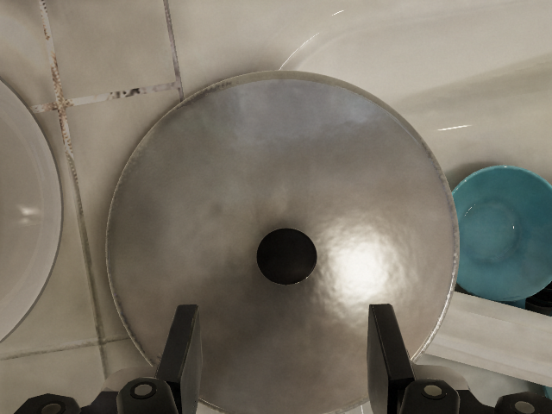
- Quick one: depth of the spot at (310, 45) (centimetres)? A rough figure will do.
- That's 29 centimetres.
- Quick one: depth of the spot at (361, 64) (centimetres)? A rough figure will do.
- That's 35 centimetres.
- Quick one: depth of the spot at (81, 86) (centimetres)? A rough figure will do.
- That's 28 centimetres.
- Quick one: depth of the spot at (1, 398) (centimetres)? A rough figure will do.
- That's 28 centimetres.
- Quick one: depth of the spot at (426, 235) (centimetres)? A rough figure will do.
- That's 26 centimetres.
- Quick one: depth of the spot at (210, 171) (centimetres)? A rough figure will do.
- That's 25 centimetres.
